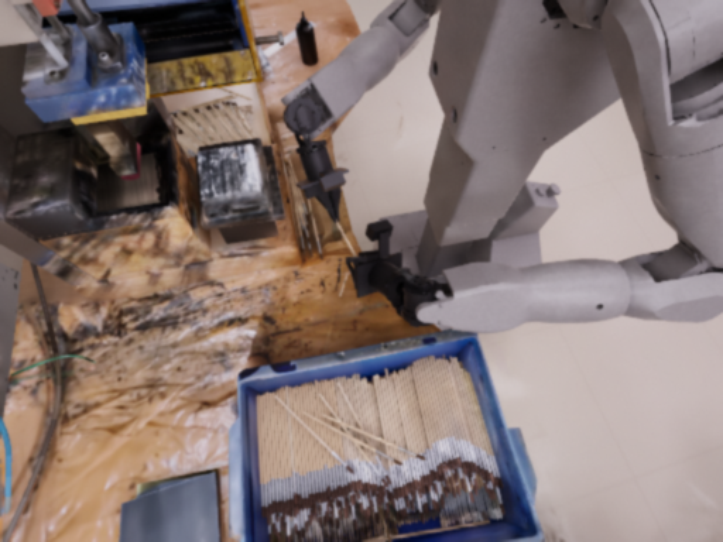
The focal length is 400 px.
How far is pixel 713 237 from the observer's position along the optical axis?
1.797 ft

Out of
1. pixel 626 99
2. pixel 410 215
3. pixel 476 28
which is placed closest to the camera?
pixel 626 99

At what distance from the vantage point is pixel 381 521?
0.715 meters

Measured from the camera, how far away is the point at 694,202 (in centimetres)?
51.6

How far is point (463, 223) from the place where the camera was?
1.044m

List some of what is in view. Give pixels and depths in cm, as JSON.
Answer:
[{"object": "dark grey block", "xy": [226, 179], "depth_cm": 73.7}]

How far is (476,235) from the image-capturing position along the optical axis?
1.150m

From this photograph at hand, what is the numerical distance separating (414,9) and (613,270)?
2.397ft

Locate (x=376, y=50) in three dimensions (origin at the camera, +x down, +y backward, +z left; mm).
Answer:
(-468, -851, -31)

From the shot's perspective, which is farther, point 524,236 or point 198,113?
point 524,236

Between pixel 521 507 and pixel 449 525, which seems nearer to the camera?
pixel 521 507

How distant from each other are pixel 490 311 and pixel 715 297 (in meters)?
0.332

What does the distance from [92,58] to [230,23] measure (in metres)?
0.202

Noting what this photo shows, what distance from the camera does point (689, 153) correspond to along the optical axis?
0.472 meters

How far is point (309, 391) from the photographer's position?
78.0 cm

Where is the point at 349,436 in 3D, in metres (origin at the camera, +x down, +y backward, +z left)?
(0.302, -0.731, 0.022)

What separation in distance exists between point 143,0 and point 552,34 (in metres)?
0.565

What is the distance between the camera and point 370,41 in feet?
2.794
